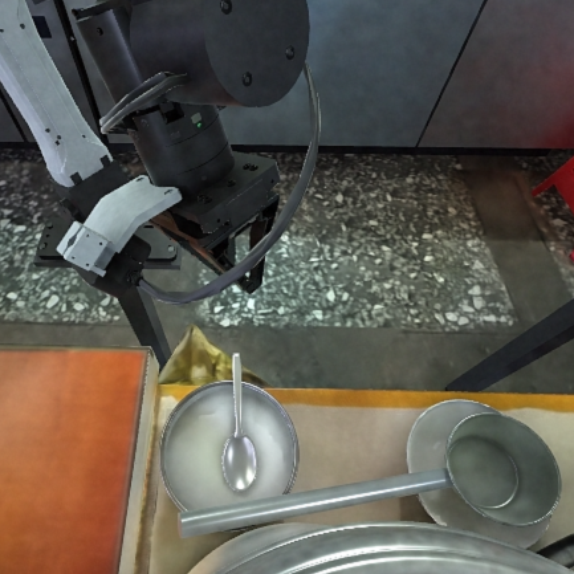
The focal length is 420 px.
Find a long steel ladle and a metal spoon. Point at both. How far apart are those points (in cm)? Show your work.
Long steel ladle: pixel (507, 492), depth ≈ 53.4 cm
Metal spoon: pixel (239, 473), depth ≈ 50.0 cm
Difference across the image ≈ 34.3 cm
Depth difference = 53.4 - 50.0 = 3.4 cm
Distance = √(difference across the image² + depth difference²) = √(34.3² + 3.4²) = 34.5 cm
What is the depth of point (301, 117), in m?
1.423
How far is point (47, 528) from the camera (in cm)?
42.1
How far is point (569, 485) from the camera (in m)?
0.557
